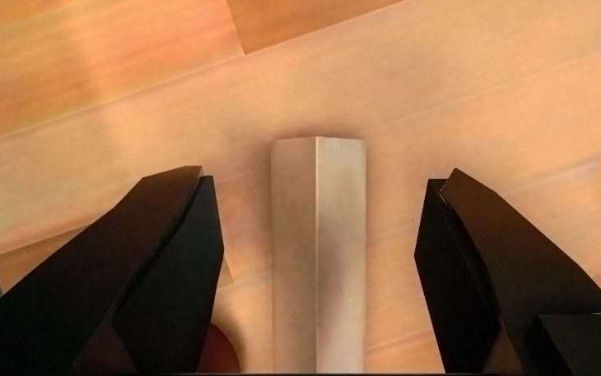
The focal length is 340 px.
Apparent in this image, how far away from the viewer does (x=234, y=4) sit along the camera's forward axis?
0.094m

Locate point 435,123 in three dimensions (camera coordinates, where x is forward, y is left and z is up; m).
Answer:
(0.092, -0.038, 0.018)

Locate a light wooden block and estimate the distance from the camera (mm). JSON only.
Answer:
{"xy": [335, 234], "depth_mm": 82}

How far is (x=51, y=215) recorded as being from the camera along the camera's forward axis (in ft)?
0.344

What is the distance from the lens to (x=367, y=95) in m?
0.093

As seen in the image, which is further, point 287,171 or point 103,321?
point 287,171

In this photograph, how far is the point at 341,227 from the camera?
3.34 inches

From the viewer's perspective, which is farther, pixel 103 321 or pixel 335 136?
pixel 335 136

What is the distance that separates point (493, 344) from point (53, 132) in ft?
0.381

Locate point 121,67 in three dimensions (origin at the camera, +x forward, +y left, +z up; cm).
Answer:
(9.9, 4.9, 3.4)

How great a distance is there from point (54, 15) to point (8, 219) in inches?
2.31

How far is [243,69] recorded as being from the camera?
0.314ft

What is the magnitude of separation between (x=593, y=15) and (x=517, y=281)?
0.294 feet

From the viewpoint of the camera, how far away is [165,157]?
10.0 cm

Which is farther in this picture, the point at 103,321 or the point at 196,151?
the point at 196,151

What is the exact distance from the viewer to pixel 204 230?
67 mm

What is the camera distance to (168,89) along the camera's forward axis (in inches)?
3.86
